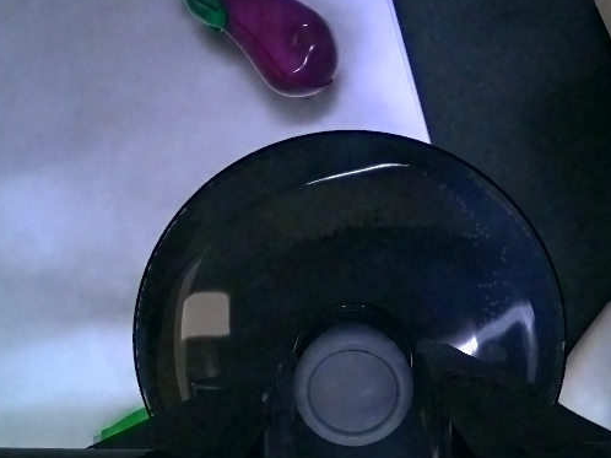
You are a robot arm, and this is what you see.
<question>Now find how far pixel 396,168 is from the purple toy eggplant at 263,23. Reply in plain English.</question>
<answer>I'd say 4.4 inches.</answer>
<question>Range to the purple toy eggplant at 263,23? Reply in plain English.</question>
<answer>That's 7.2 inches.</answer>
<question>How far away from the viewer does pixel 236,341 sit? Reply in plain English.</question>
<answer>Looks like 4.4 inches.</answer>
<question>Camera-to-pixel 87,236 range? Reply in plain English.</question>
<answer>9.1 inches from the camera.</answer>
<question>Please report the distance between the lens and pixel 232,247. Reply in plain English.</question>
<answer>I'd say 4.3 inches.</answer>
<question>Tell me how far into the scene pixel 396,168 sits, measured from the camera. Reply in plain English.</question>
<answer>4.1 inches.</answer>
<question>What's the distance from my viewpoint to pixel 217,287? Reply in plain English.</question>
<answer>4.4 inches from the camera.</answer>
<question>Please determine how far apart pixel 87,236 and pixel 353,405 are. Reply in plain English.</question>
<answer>Straight line: 7.3 inches.</answer>
